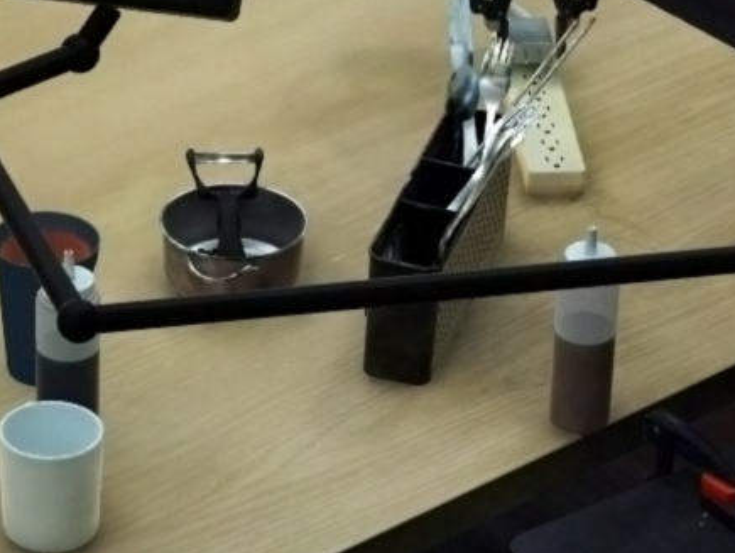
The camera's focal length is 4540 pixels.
**Can you tell how far the half full sauce bottle at [578, 313] is from the camera? Tell me briefly.**
The half full sauce bottle at [578, 313] sits about 349 cm away.

**From the viewpoint of this shot, is the point at [2, 543] under 200 cm away? (yes/no)**
no

**Depth to the point at [262, 29], please. Tell me briefly.**
About 410 cm from the camera.

**From this vantage point, how far off is the knife at [458, 10]? Tell me briefly.**
It's about 378 cm away.

**Which is at less depth: the point at [120, 92] or the white mug at [59, 474]? Tell me briefly.**
the white mug at [59, 474]

